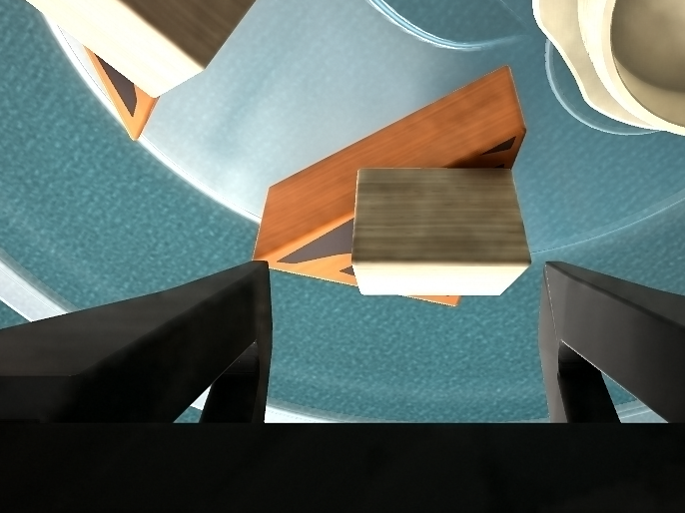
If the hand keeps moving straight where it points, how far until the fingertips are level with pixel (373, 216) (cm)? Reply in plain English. Roughly 1.3 cm.
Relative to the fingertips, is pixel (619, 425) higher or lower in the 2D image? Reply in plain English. Pixel (619, 425) is lower in the 2D image.
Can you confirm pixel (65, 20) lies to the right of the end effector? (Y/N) N
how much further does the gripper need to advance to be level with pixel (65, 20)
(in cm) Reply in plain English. Still 2.0 cm.
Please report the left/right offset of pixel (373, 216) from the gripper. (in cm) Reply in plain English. Roughly 0.5 cm to the left for pixel (373, 216).
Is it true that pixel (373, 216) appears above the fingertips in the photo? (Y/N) Y.
